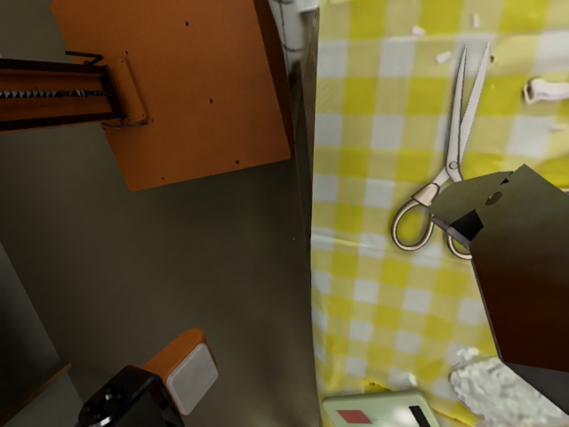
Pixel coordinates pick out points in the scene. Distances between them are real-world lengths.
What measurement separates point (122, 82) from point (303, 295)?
41.87 inches

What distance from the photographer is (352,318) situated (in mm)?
380

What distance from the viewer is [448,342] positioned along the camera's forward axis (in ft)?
1.137

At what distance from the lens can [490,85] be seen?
244 mm

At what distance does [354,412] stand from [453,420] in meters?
0.130

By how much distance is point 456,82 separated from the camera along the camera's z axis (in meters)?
0.247

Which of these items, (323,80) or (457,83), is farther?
(323,80)

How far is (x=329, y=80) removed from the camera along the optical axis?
11.17 inches

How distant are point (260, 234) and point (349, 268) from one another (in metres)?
0.956

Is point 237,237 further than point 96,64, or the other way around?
point 237,237

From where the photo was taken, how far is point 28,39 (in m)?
1.322

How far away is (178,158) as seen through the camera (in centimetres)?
89.7

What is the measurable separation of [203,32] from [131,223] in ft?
3.751

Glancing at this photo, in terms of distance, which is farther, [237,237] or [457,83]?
[237,237]

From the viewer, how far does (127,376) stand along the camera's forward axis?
5.01 inches

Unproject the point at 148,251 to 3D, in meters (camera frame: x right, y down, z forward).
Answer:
(-0.737, 0.205, 1.584)

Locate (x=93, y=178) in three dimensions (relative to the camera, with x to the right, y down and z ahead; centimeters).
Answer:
(-99.2, -18.3, 151.6)
